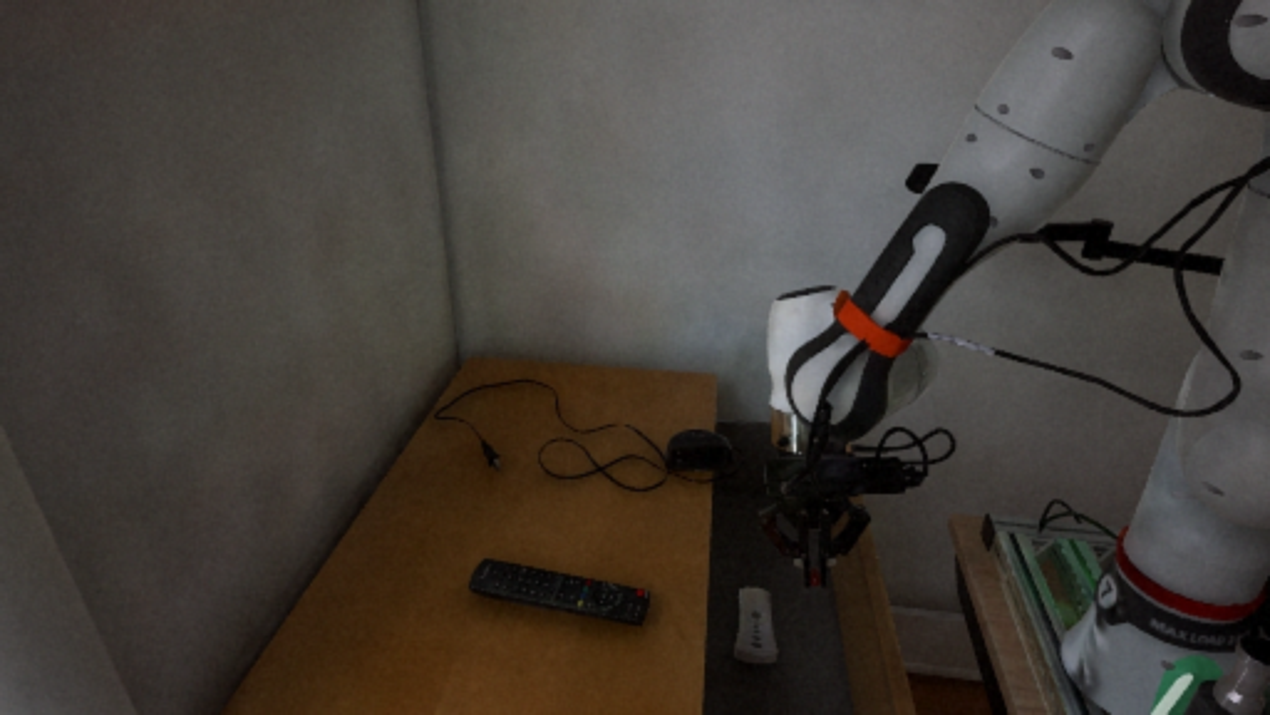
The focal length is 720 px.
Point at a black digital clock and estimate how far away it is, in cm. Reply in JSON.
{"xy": [695, 458], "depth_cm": 107.5}
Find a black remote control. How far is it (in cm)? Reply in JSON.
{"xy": [569, 594], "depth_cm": 83.1}
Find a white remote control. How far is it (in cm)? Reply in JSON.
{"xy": [760, 624], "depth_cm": 107.8}
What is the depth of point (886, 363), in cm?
63.3
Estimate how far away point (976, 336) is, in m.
1.315
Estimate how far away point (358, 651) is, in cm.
78.8
